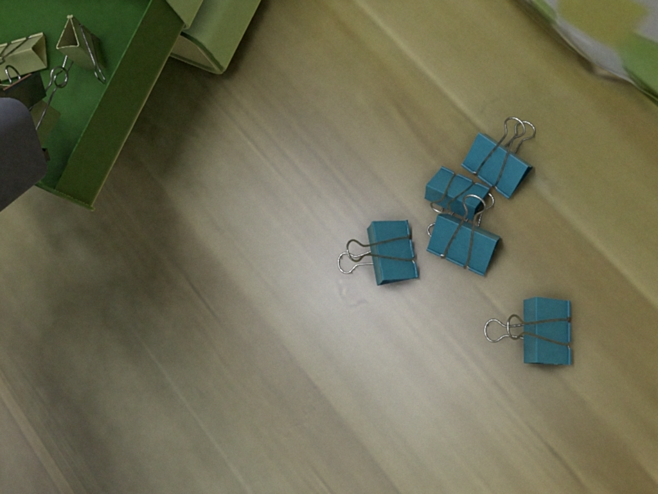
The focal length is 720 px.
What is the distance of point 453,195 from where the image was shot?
514 millimetres

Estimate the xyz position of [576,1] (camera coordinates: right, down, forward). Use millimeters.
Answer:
(162, -161, 471)

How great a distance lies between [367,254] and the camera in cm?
50.8

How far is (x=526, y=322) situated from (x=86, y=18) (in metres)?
0.39

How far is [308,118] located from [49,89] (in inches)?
7.74

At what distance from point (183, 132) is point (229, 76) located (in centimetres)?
6.0

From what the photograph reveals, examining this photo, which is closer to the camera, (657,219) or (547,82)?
(657,219)

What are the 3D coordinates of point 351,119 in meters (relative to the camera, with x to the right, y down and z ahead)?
(0.018, -0.100, 0.563)

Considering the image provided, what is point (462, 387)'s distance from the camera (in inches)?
19.93

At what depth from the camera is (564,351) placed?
0.49 m

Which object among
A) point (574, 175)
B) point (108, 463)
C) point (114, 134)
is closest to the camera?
point (114, 134)

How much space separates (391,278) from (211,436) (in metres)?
0.18

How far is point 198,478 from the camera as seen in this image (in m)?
0.54

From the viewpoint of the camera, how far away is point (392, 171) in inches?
21.58

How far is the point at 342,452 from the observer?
516mm

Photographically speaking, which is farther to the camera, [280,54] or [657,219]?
[280,54]

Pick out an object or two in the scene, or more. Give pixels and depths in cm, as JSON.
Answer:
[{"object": "blue binder clip", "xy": [488, 157], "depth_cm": 51.8}]

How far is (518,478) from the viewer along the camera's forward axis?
487 millimetres
